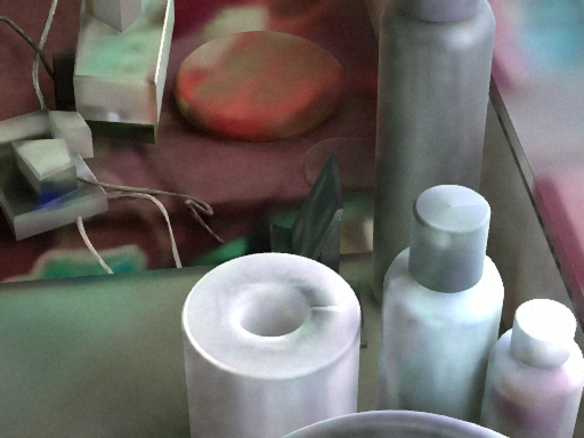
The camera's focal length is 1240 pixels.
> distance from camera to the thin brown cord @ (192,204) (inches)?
39.7 inches, roughly.
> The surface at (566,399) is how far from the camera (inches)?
25.1 inches.
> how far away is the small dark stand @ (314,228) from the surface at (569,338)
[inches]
approx 8.9 inches
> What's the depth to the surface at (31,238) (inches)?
The camera is 42.5 inches from the surface at (31,238).
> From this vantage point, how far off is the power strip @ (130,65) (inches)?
It's roughly 44.8 inches from the lens.
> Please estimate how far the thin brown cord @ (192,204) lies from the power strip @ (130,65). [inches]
Straight line: 7.7 inches.
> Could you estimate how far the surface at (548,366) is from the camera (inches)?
Its depth is about 24.8 inches.
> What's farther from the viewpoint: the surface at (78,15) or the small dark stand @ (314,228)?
Farther: the surface at (78,15)
